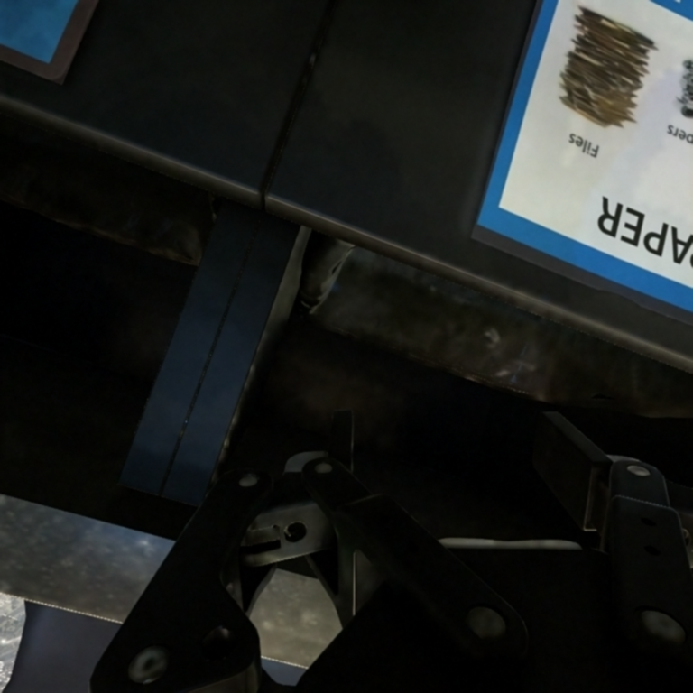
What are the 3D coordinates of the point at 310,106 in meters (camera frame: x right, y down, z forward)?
(-0.016, -0.111, 0.204)

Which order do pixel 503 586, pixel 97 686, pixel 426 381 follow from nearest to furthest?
pixel 97 686 → pixel 503 586 → pixel 426 381

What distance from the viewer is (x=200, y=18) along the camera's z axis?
0.199 meters

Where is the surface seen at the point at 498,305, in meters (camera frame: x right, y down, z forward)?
(0.222, -0.060, 0.647)

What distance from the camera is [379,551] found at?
81 mm

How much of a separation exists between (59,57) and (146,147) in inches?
1.95

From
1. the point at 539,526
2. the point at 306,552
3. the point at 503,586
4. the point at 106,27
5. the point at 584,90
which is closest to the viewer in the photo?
the point at 503,586

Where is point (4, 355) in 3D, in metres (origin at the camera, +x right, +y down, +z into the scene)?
(-0.396, 0.011, 0.512)

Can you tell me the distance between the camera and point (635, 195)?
227 mm

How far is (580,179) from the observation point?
22.3 cm

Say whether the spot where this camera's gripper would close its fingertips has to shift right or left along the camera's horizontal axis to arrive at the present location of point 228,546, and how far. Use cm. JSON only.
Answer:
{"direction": "left", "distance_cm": 5.9}

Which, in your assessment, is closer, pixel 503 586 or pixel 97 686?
pixel 97 686

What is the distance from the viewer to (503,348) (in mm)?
646

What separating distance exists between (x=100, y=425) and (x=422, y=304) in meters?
0.442

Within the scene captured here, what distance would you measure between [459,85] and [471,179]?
4.8cm

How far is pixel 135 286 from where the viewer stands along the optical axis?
30.17 inches

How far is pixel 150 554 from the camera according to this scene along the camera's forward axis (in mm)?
168

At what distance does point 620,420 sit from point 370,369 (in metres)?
0.409

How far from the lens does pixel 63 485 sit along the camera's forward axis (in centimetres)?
18.8

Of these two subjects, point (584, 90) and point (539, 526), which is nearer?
point (584, 90)

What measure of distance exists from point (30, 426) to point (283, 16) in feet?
0.855

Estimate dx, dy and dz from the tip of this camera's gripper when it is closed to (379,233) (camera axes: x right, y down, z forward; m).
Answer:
(-0.020, -0.083, 0.037)

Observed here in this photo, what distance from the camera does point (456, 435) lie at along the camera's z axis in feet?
2.753

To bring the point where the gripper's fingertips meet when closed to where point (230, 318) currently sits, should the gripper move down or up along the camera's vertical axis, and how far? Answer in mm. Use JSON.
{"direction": "up", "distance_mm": 44}

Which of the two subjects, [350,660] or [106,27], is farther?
[106,27]

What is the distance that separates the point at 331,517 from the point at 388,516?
15mm

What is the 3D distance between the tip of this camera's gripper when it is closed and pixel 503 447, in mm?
653
